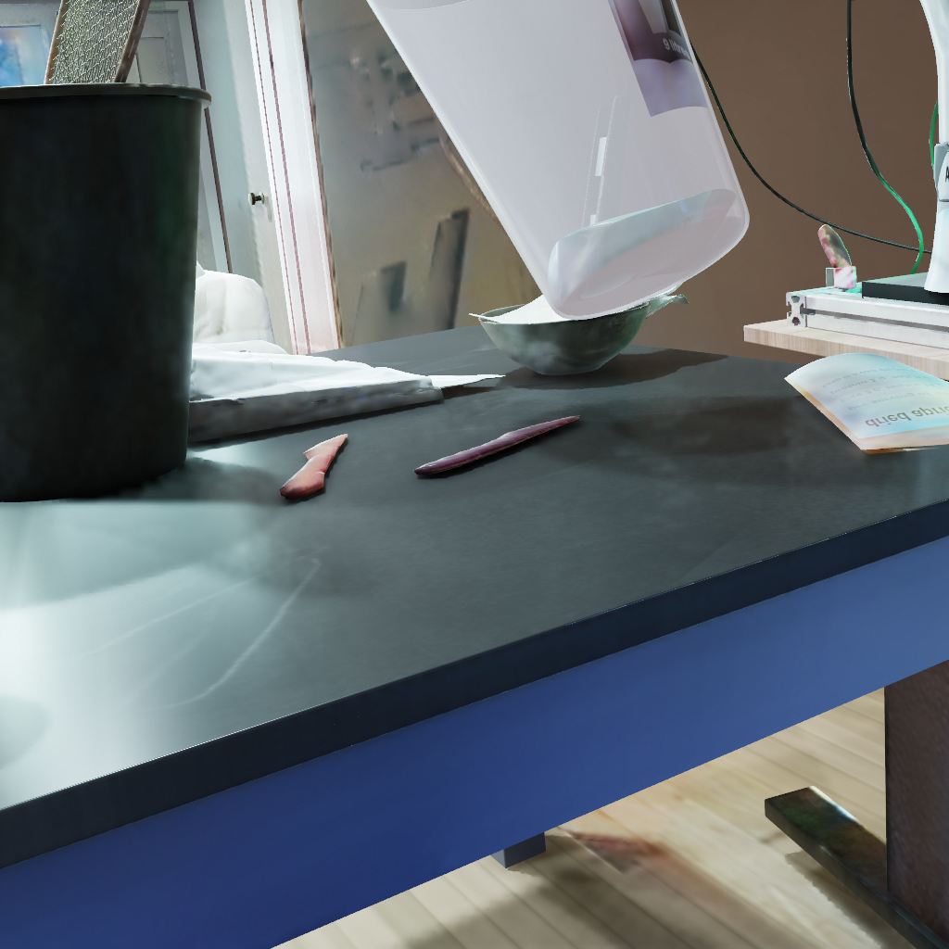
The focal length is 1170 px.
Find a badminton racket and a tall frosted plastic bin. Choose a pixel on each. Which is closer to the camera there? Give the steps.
Badminton racket: at (138, 30), depth: about 75.5 cm
Tall frosted plastic bin: at (554, 148), depth: about 83.5 cm
Depths: 75.5 < 83.5
Closer to the camera: badminton racket
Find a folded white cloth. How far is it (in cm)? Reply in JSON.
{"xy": [254, 396], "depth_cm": 98.4}
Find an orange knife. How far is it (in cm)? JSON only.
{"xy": [324, 454], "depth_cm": 86.9}
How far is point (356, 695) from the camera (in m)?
0.473
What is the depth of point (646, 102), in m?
0.822
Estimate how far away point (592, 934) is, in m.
1.495
